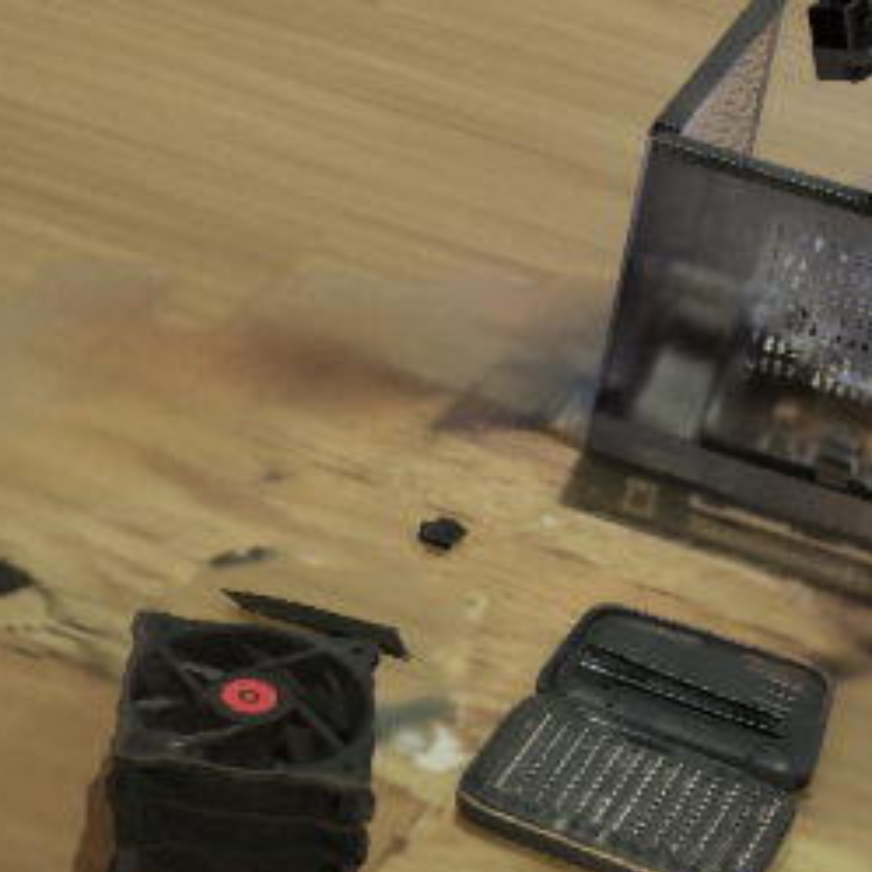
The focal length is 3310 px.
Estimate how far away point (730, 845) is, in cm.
164.7
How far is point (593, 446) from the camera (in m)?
1.969
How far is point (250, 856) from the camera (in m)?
1.560
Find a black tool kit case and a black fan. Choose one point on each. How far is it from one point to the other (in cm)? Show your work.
Black tool kit case: at (597, 737), depth ≈ 170.4 cm
Black fan: at (302, 695), depth ≈ 161.3 cm
Difference across the image ≈ 14.6 cm
Depth difference = 170.4 - 161.3 = 9.1 cm
Straight-line distance = √(difference across the image² + depth difference²) = √(14.6² + 9.1²) = 17.2 cm
